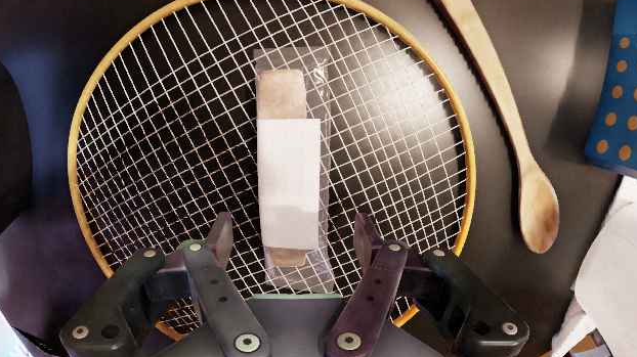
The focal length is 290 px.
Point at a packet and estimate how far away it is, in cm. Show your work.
Position in the image: (300, 91)
Edge pixels: (258, 170), (329, 169)
Size in the image = √((329 − 258)² + (170 − 169)²) = 71 px
True size ≈ 3.8 cm
Depth = focal length × true size / size in the image = 290 × 3.8 / 71 = 15.5 cm
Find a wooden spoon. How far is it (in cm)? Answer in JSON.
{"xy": [465, 26], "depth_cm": 14.6}
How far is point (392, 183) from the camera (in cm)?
18.4
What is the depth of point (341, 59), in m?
0.164
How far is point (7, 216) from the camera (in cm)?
15.6
